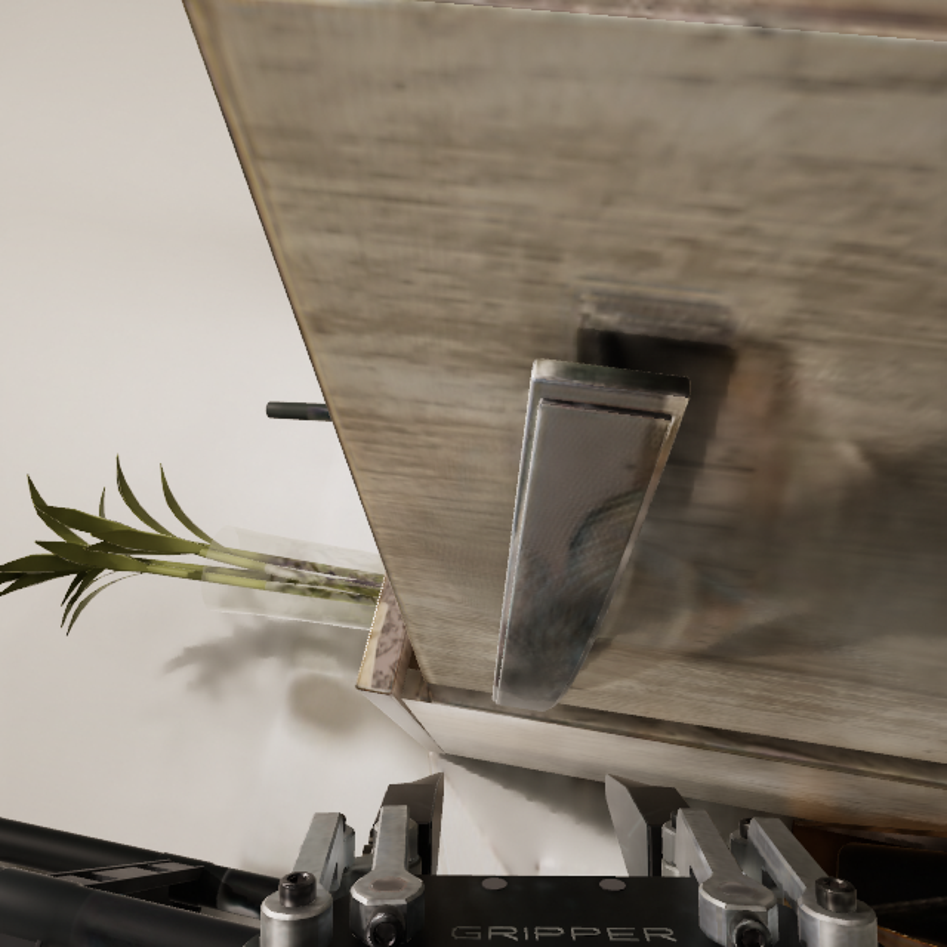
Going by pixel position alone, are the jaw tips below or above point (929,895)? Above.
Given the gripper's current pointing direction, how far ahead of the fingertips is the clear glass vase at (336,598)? 16.7 inches.
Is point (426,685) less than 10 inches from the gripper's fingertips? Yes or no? Yes.
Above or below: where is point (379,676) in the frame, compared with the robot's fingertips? Above.
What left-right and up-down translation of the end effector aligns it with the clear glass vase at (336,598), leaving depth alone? 5.6 inches left / 1.0 inches up.
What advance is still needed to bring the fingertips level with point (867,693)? 1.6 inches.
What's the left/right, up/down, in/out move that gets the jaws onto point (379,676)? 2.4 inches left / 0.4 inches up / 4.7 inches forward.
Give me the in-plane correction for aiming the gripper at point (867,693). 4.8 inches right / 0.7 inches up.
